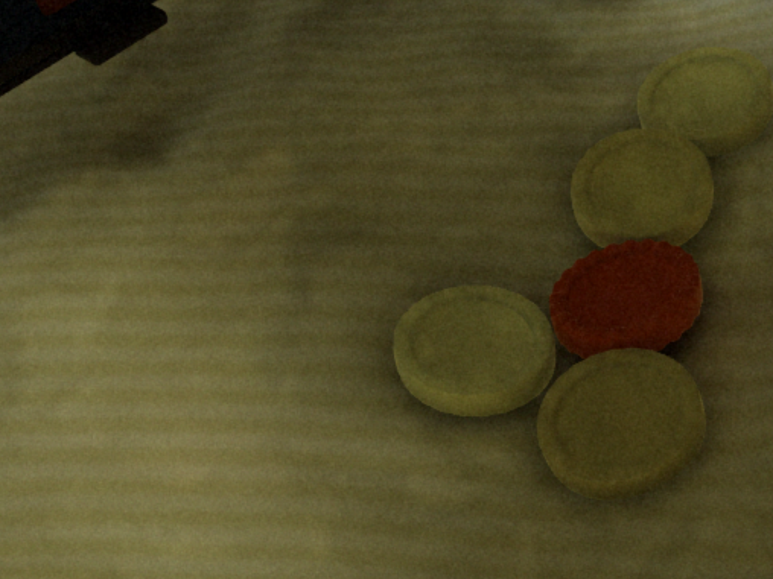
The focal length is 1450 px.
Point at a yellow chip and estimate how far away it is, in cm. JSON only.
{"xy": [658, 423], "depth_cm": 27.6}
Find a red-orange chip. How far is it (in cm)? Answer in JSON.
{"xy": [658, 297], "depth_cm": 29.8}
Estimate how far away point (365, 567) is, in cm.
26.3
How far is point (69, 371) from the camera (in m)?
0.306
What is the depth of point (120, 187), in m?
0.352
